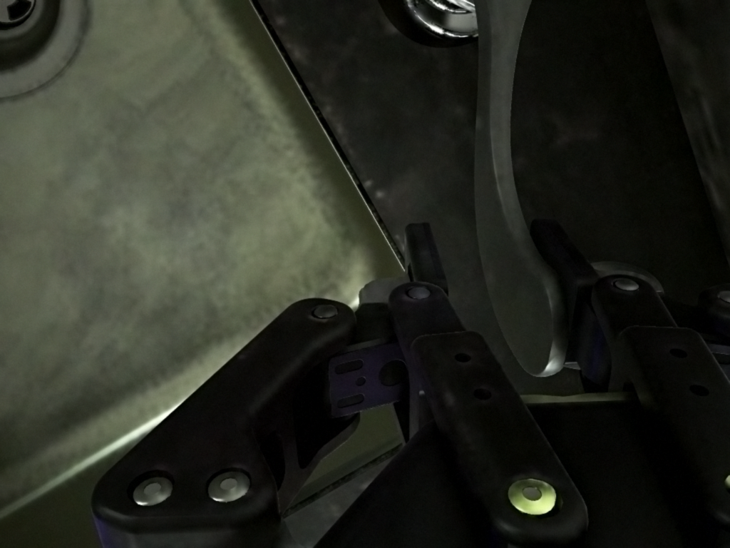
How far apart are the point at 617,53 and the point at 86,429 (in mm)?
370

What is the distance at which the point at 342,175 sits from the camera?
1.177ft

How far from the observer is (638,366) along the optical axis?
9.6cm

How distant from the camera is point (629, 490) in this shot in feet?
0.265

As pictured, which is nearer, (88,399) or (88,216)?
(88,216)

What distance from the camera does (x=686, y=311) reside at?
126 millimetres

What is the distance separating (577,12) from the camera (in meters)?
0.225

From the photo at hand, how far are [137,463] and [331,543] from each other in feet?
0.095

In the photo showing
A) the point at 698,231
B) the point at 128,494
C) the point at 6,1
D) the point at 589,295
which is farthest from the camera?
the point at 6,1

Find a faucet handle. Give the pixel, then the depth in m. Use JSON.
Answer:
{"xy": [508, 260], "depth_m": 0.160}

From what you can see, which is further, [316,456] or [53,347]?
[53,347]

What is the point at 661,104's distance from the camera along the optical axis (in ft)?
0.797

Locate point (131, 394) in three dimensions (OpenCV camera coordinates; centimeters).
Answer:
(-15.0, 7.7, 40.3)

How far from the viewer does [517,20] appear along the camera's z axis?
0.158 metres

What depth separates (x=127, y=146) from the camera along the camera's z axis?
0.355m

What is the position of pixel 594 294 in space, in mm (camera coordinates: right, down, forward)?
(46, 4, 125)

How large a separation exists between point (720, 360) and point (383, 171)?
140 mm

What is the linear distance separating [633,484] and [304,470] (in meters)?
0.057
